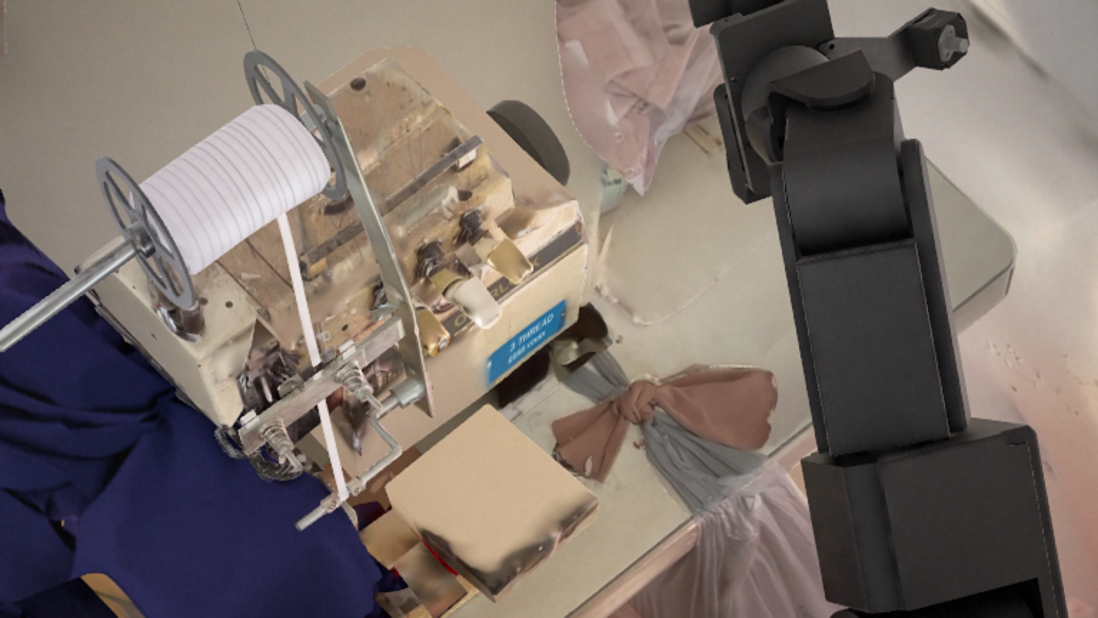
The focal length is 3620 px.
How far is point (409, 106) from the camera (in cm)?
192.1
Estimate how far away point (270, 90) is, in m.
1.753
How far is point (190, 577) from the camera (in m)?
1.910
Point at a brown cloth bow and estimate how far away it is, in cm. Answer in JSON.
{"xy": [721, 405], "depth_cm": 205.2}
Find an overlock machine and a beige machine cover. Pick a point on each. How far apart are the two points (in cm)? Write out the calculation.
Overlock machine: at (202, 281), depth ≈ 186.4 cm
Beige machine cover: at (482, 477), depth ≈ 199.4 cm
Difference in the image plane ≈ 17.8 cm
Depth difference = 199.4 - 186.4 = 13.0 cm
Total distance = √(difference in the image plane² + depth difference²) = √(17.8² + 13.0²) = 22.0 cm
